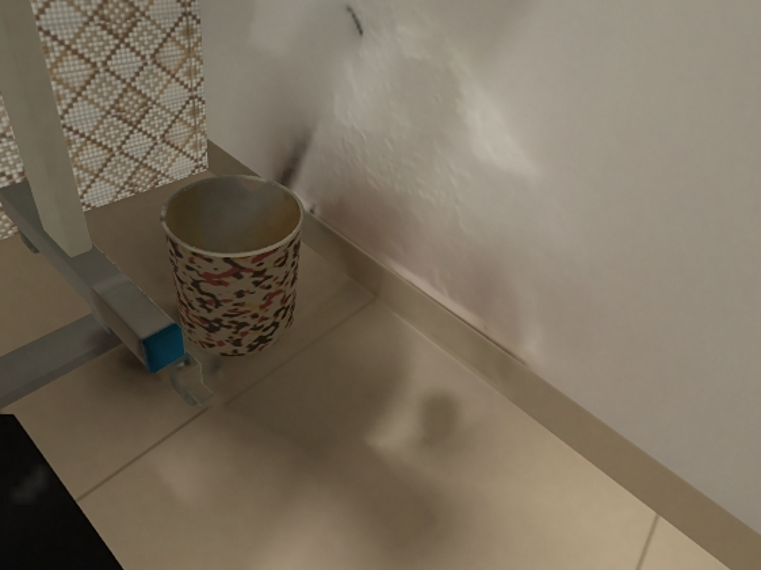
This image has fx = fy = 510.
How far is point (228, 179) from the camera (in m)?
0.94
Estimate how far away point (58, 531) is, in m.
0.46
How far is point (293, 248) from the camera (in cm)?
85.6
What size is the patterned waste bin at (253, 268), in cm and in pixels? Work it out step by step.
Real size ~ 32.7 cm
Edges: (224, 174), (259, 351)
Size in the image = sqrt((259 - 224)**2 + (351 - 174)**2) = 180 px
